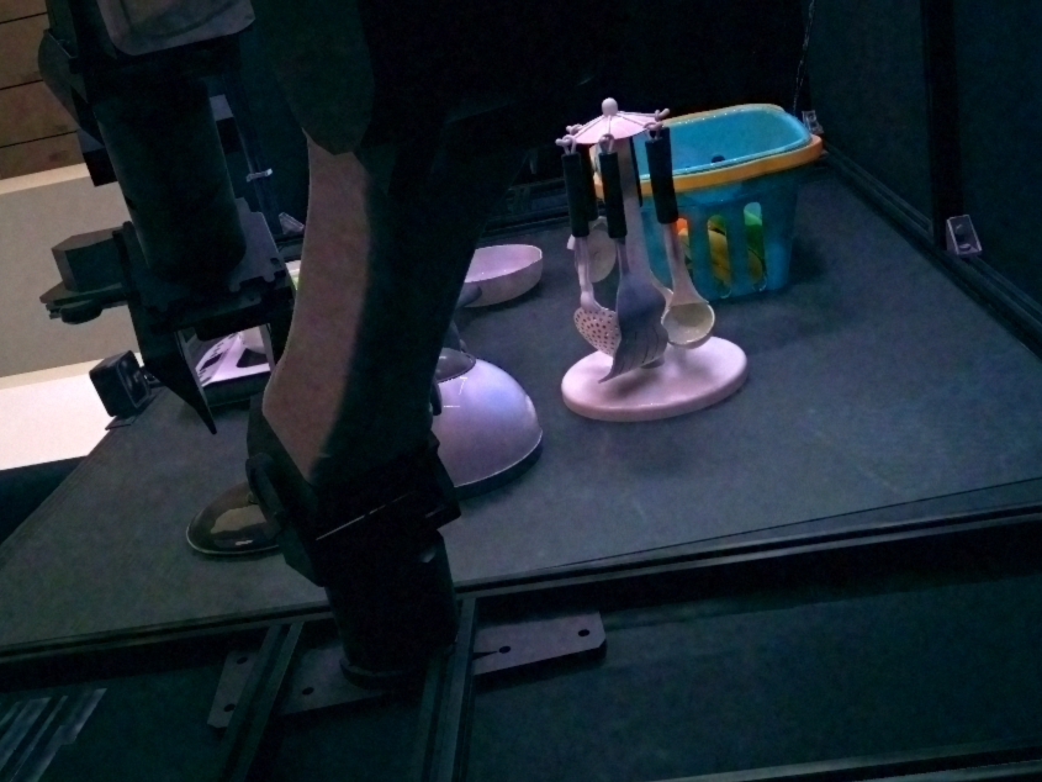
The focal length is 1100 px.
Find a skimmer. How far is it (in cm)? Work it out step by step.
Pixel: (577, 188)
Edges: (562, 165), (602, 352)
Span in pixels = sqrt((602 - 562)^2 + (352 - 165)^2) = 191 px
True span: about 14.5 cm
Depth = focal length * true span / span in pixels = 1100 * 14.5 / 191 = 83.5 cm
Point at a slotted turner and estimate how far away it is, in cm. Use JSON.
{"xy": [641, 343], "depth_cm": 77.3}
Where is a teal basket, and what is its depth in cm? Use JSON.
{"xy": [765, 190], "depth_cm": 89.5}
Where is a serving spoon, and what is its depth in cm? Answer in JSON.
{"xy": [683, 327], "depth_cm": 80.9}
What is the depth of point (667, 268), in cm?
94.8
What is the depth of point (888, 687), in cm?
47.4
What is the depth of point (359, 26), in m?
0.28
